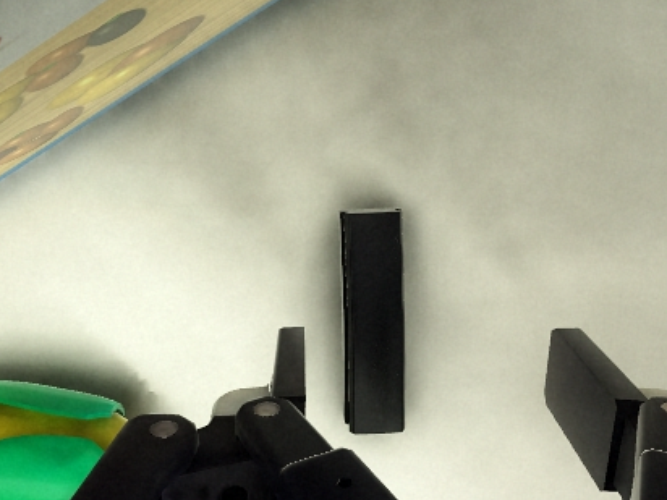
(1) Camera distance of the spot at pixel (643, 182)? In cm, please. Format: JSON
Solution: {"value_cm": 22}
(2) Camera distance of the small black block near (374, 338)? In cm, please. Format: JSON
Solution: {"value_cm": 20}
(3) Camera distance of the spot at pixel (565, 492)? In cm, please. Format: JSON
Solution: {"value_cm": 23}
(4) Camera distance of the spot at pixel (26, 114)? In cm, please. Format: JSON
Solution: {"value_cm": 16}
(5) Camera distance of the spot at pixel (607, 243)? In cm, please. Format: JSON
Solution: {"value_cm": 22}
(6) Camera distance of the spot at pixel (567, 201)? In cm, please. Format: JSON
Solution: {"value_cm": 22}
